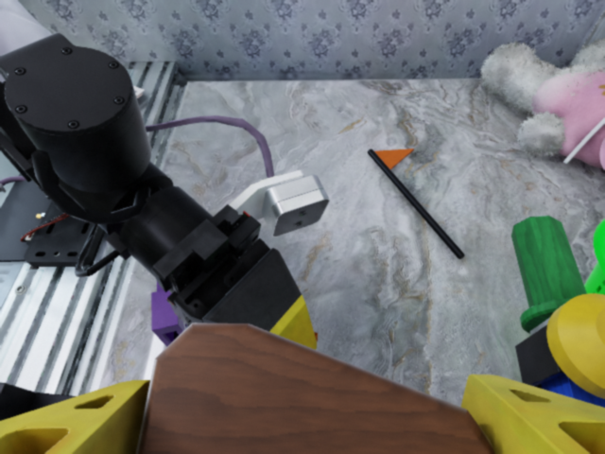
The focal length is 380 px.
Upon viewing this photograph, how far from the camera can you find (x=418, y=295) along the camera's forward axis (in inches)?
15.76

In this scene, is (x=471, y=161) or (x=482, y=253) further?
(x=471, y=161)

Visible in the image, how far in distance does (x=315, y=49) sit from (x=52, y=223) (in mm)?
479

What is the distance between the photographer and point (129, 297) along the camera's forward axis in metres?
0.40

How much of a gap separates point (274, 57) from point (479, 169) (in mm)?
390

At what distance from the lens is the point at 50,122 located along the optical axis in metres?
0.18

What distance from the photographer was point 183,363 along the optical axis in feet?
0.26

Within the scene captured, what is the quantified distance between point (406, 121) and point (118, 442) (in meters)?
0.56

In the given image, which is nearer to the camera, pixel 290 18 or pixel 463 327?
pixel 463 327

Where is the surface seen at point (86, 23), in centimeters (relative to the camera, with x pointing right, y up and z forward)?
(-34.8, 32.9, 61.6)

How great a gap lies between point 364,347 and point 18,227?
42.2 cm

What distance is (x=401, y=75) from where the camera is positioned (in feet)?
2.26

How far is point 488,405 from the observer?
7.7cm

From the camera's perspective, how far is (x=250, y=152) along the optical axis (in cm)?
53.0

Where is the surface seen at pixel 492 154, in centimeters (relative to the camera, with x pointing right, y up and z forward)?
(25.9, 9.9, 52.1)

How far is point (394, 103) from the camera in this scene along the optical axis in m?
0.59
